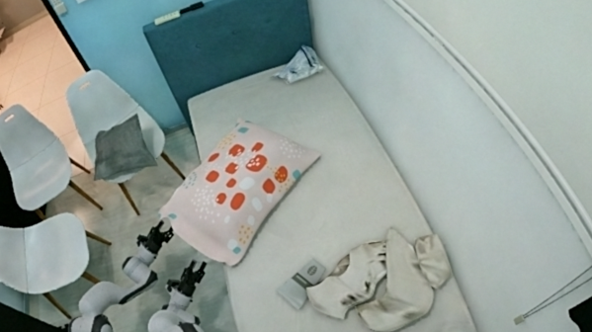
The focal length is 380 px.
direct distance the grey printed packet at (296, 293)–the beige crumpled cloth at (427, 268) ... 0.5 m
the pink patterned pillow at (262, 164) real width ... 0.4 m
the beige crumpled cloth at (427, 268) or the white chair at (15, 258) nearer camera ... the beige crumpled cloth
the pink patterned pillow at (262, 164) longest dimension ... 0.7 m
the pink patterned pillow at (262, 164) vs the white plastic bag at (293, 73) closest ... the pink patterned pillow
